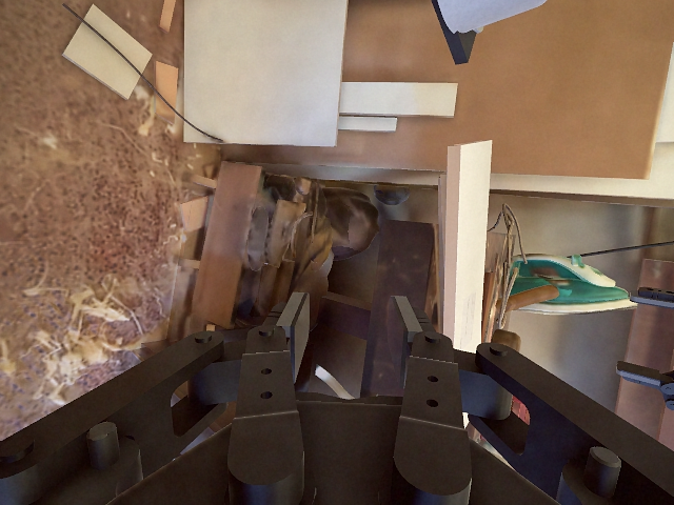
(1) please estimate depth for the point at (428, 160)
A: 45cm B: 86cm C: 309cm D: 162cm
Solution: B
(2) please estimate depth for the point at (349, 315)
A: 201cm B: 107cm C: 57cm D: 375cm
Solution: B
(3) please estimate depth for the orange-brown wooden strip @ (165, 15)
A: 90cm B: 171cm
Solution: A
(4) please estimate depth for the cream wood offcut @ (105, 60)
A: 131cm B: 81cm
Solution: B
(5) please estimate depth for the point at (108, 48)
A: 160cm B: 82cm
Solution: B
